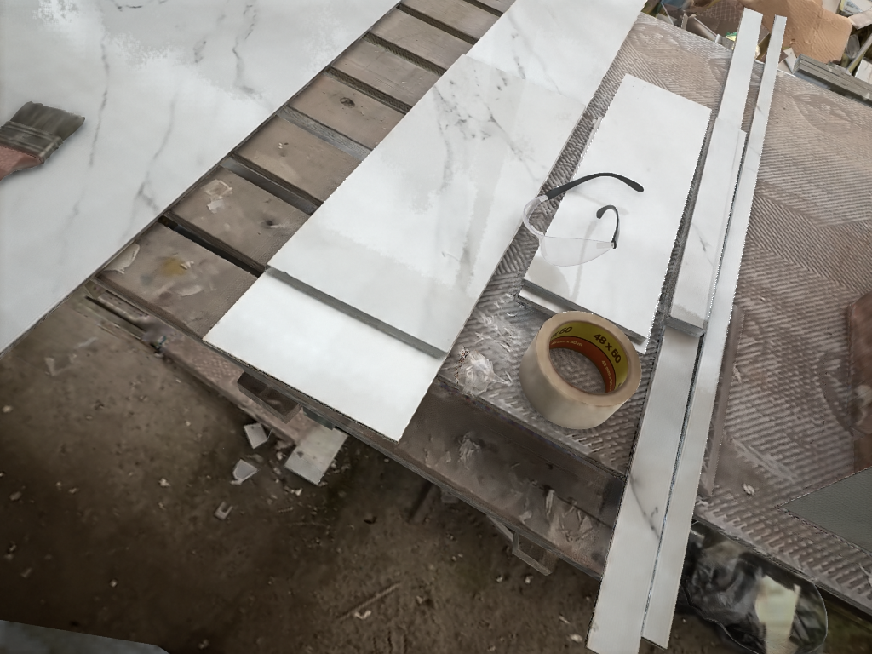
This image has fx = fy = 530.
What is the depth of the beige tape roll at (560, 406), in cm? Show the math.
Actual span: about 11.4 cm
Edge pixels: (536, 411), (618, 328)
Span in pixels = sqrt((618 - 536)^2 + (411 - 328)^2) = 117 px
Distance = focal length * actual span / span in pixels = 530 * 11.4 / 117 = 51.6 cm
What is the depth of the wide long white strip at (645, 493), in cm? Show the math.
Actual span: about 4.1 cm
Edge pixels: (623, 487), (668, 499)
Span in pixels = sqrt((668 - 623)^2 + (499 - 487)^2) = 47 px
Distance = focal length * actual span / span in pixels = 530 * 4.1 / 47 = 46.2 cm
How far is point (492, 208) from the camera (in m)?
0.617
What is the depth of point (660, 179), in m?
0.680
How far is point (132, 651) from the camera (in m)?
0.845
